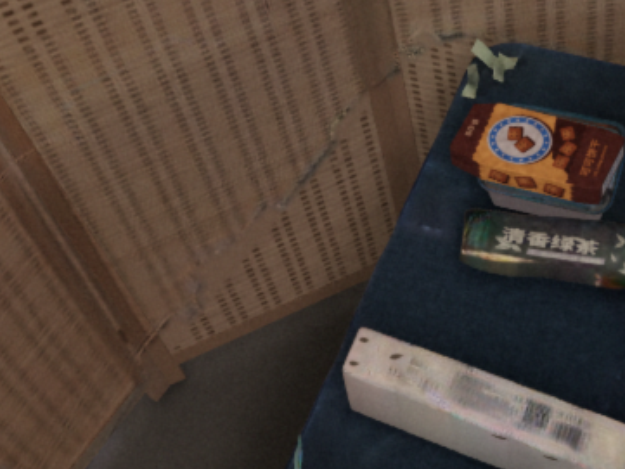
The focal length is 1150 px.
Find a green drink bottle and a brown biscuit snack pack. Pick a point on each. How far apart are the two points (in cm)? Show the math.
Green drink bottle: pixel (541, 241), depth ≈ 111.4 cm
Brown biscuit snack pack: pixel (580, 173), depth ≈ 112.2 cm
Offset across the image ≈ 7.6 cm
Depth offset = 112.2 - 111.4 = 0.8 cm
Total distance = √(offset across the image² + depth offset²) = √(7.6² + 0.8²) = 7.6 cm
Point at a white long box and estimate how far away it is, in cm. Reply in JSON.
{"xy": [489, 424], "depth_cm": 97.9}
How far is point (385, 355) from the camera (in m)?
1.023
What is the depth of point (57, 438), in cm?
171.5
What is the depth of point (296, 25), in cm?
152.5
